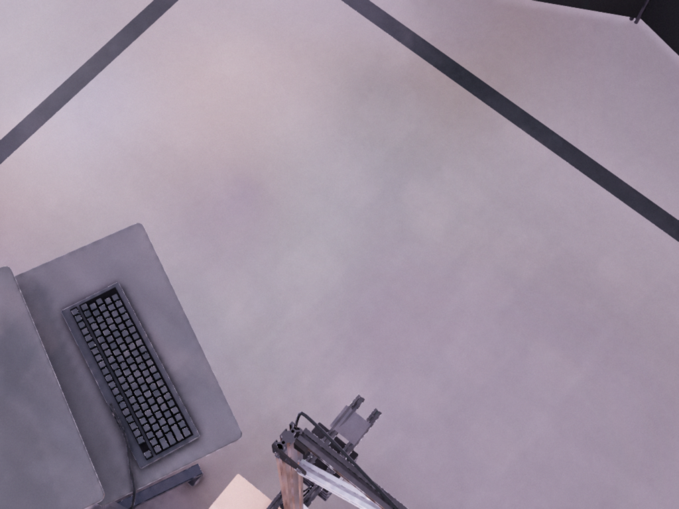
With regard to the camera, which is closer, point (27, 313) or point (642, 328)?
point (27, 313)

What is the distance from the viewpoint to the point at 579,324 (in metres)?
3.501

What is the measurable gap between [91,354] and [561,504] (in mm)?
1641

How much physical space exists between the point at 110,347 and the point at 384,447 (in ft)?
3.843

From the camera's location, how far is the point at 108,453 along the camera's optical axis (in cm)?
240.2

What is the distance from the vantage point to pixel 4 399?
235.0 centimetres

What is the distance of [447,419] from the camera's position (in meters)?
3.364

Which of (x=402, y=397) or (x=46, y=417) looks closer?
(x=46, y=417)

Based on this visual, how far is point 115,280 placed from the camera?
8.389 feet

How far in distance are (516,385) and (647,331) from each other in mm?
504

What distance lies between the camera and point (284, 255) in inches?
139.70

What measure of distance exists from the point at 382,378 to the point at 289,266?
19.91 inches

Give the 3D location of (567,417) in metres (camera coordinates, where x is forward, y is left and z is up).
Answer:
(3.382, -0.755, -0.541)

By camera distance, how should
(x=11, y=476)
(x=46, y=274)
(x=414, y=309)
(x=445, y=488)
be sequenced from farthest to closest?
(x=414, y=309) > (x=445, y=488) > (x=46, y=274) > (x=11, y=476)

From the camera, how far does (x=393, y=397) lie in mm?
3383

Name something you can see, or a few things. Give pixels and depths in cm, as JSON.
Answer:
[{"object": "keyboard", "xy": [142, 413], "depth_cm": 241.6}]

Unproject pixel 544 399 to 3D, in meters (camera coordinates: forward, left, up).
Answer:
(3.401, -0.680, -0.484)

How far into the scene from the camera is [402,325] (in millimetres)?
3475
